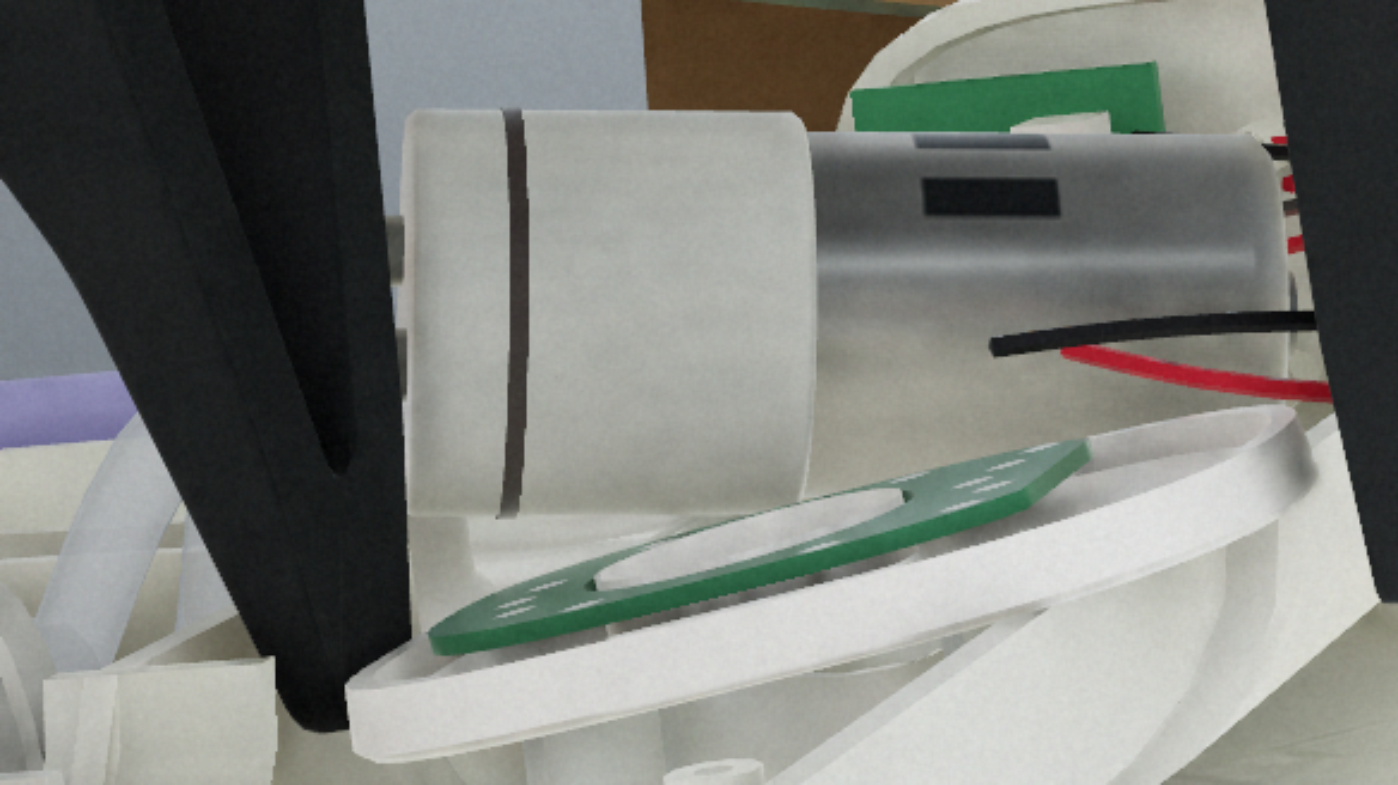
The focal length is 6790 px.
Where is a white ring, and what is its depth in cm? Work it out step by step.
Position in the image: (647, 601)
Endpoints: (347, 701), (1316, 458)
Apparent size = sqrt((1316 - 347)**2 + (701 - 458)**2) = 999 px
Physical size ~ 5.8 cm
Depth = focal length * physical size / apparent size = 6790 * 5.8 / 999 = 39.4 cm
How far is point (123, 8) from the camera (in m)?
0.389
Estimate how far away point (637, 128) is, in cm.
44.7
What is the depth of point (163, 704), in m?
0.399
